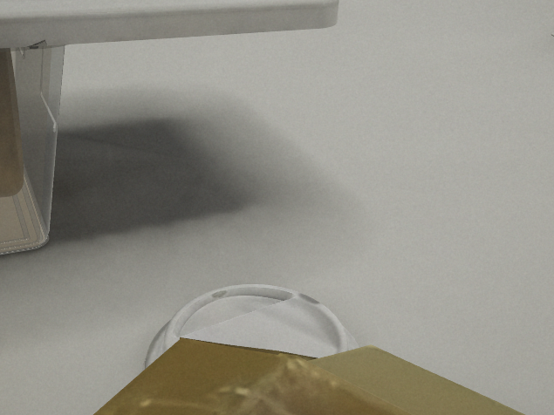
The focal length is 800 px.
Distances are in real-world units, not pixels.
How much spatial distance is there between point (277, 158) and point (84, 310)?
0.190 m

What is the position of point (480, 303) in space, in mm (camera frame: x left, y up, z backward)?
(-95, -45, -372)

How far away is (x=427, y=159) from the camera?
0.514 metres

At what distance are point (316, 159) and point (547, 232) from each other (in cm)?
15.0

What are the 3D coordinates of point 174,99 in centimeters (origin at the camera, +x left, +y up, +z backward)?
(7.6, 7.9, -59.1)

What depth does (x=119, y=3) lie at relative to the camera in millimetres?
352

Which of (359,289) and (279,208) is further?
(279,208)

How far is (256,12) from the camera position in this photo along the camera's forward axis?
0.368 metres

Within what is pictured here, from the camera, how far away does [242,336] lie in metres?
0.313

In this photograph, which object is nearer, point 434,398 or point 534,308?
point 434,398

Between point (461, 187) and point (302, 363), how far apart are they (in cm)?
27.3

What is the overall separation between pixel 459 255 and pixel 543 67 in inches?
13.86

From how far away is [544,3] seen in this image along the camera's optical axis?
0.908 meters

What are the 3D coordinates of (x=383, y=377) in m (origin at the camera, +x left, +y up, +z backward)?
(-0.033, -0.052, -0.243)

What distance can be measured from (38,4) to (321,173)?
207mm

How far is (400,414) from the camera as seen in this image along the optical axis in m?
0.222

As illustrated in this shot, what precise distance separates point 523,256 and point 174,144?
9.15 inches

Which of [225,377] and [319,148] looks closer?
[225,377]

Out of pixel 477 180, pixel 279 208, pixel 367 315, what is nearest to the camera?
pixel 367 315

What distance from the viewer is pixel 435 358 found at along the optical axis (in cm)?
33.5

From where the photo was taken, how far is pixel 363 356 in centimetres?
25.4

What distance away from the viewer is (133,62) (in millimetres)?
664

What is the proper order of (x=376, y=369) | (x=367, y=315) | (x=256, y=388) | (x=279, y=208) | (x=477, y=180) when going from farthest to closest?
(x=477, y=180), (x=279, y=208), (x=367, y=315), (x=376, y=369), (x=256, y=388)
